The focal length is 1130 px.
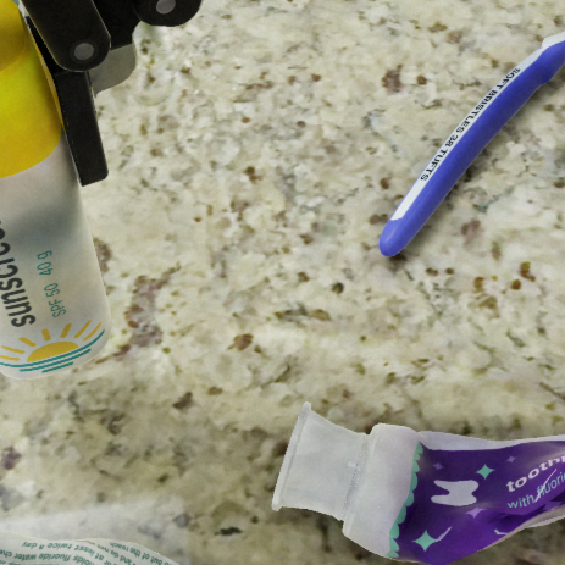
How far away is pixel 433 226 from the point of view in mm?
392

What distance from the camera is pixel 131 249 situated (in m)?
0.387

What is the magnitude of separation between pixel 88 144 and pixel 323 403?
0.445 feet

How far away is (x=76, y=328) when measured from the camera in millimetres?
298

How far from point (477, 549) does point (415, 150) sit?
6.36 inches

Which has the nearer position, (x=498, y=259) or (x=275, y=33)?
(x=498, y=259)

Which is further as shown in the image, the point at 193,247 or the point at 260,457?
the point at 193,247

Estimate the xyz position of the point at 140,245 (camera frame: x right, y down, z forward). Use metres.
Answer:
(-0.049, -0.013, 0.388)

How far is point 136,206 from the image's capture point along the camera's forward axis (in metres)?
0.398

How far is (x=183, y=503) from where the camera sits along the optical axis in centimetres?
33.6

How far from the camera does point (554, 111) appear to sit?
0.421 meters

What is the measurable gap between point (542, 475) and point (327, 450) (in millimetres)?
58

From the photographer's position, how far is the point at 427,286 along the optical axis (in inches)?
14.90

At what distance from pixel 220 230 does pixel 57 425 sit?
8.9cm

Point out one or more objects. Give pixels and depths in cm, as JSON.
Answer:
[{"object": "toothbrush", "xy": [452, 158], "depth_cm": 39.1}, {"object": "white sunscreen bottle", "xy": [27, 277], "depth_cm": 27.3}]

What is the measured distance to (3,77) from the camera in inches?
8.81

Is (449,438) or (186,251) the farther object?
(186,251)

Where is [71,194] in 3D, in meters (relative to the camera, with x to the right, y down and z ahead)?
(-0.049, -0.020, 0.262)
